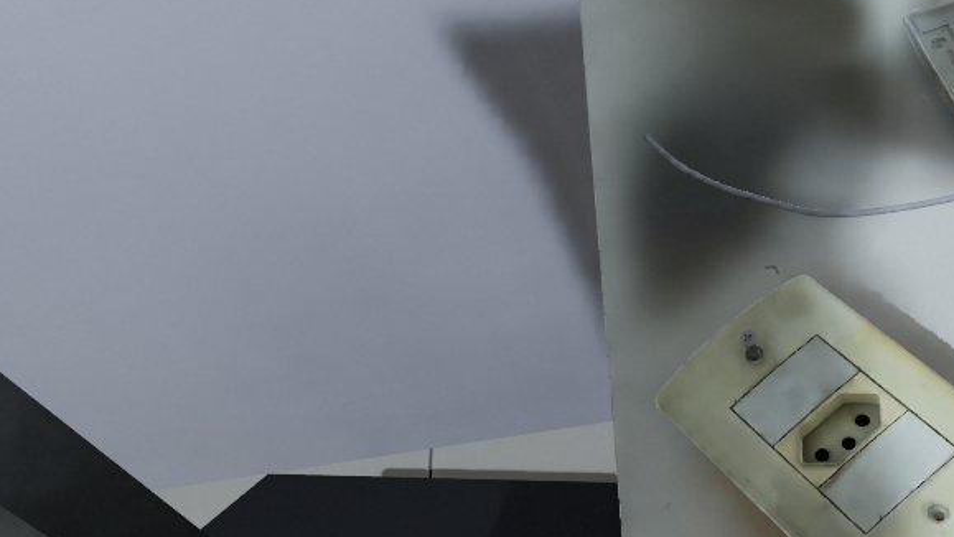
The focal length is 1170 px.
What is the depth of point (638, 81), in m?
0.614
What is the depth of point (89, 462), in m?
0.529
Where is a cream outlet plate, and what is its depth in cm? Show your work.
Location: (831, 463)
Opposite edges: (775, 523), (930, 369)
Size in the image = sqrt((930 - 775)**2 + (523 - 369)**2) = 218 px
True size ~ 7.7 cm
Distance from the camera = focal length * true size / size in the image = 1170 * 7.7 / 218 = 41.3 cm
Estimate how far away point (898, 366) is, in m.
0.411
